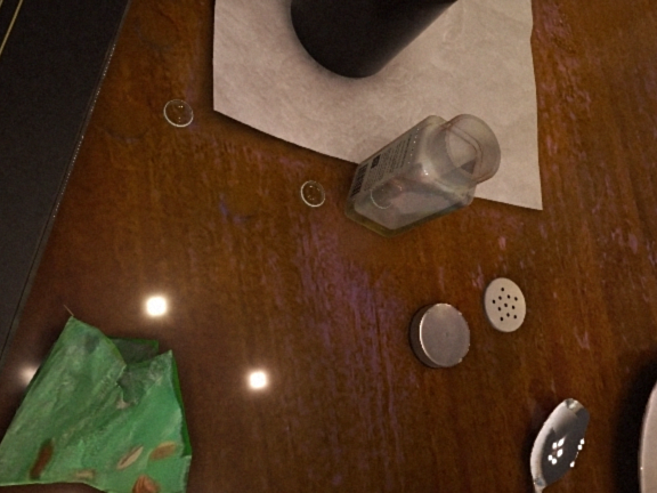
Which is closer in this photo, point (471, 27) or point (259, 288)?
point (259, 288)

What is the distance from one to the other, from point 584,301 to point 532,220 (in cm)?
8.0

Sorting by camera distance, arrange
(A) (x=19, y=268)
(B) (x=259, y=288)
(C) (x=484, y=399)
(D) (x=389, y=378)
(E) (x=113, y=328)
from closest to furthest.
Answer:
1. (A) (x=19, y=268)
2. (E) (x=113, y=328)
3. (B) (x=259, y=288)
4. (D) (x=389, y=378)
5. (C) (x=484, y=399)

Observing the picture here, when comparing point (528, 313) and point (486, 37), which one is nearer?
point (528, 313)

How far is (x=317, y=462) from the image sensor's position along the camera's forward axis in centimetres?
33.2

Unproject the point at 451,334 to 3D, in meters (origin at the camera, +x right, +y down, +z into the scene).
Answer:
(0.081, 0.059, 0.378)

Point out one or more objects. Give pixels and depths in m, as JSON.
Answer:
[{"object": "silver spoon", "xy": [558, 442], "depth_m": 0.409}, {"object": "bottle lid", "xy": [449, 344], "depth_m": 0.376}]

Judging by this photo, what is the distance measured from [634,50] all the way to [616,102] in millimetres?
78

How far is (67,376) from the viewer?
263 millimetres

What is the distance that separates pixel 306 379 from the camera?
1.114 feet

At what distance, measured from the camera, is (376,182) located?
34.2 centimetres

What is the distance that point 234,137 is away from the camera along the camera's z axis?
0.35m

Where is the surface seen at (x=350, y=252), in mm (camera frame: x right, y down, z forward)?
(15, 4, 372)

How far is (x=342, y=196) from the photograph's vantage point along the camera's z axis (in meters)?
0.38

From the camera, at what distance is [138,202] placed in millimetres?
318

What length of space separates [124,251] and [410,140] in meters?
0.17

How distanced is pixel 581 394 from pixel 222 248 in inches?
11.79

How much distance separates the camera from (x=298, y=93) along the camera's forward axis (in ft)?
1.23
